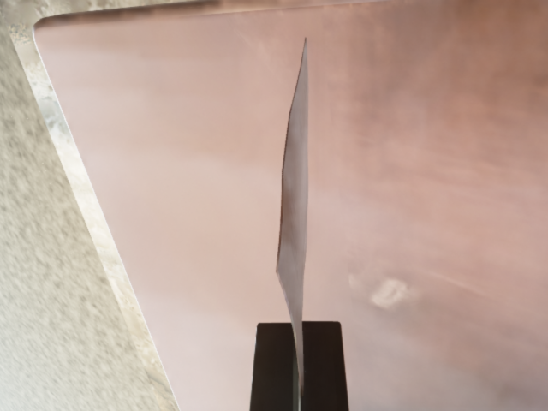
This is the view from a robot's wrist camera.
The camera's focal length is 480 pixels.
Question: Find the depth of the thin rectangular sheet at (299, 178). Report lengths in m. Round it.
Answer: 0.12 m

Question: Is point (347, 229) or point (449, 188) the nearer one?
Answer: Point (449, 188)

Question: What is the Euclidean distance between the thin rectangular sheet at (299, 178) and point (347, 229), in m? Round it.
Answer: 0.15 m

Question: Depth of point (37, 110) from the viewer, in m? Round it.
Answer: 1.31 m

Question: Need to know how much deeper point (195, 42) is than point (430, 181). Report lengths in m. Round it.
Answer: 0.03 m

Question: Which of these two is further from the camera: point (138, 239), point (180, 193)?
Answer: Point (138, 239)

Question: Quick check: how far is point (430, 181) from point (180, 193), in m? Round it.
Answer: 0.17 m

